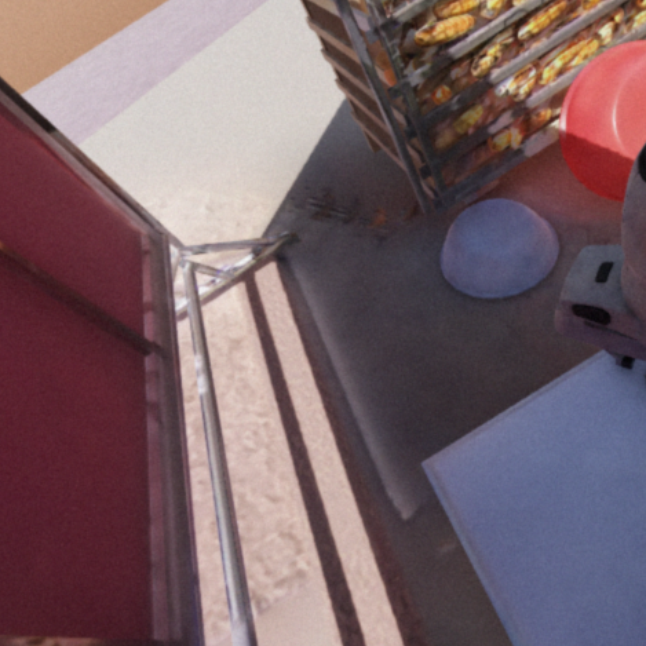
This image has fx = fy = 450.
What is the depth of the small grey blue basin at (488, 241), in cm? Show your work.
Actual size ≈ 29.9 cm
Edge pixels: (453, 222), (541, 280)
Size in pixels = √((541 − 453)² + (280 − 222)²) = 105 px
Distance from the camera = focal length × actual size / size in pixels = 450 × 29.9 / 105 = 128.1 cm
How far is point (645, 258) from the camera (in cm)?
27.9
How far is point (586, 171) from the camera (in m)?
1.21
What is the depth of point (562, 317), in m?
0.42
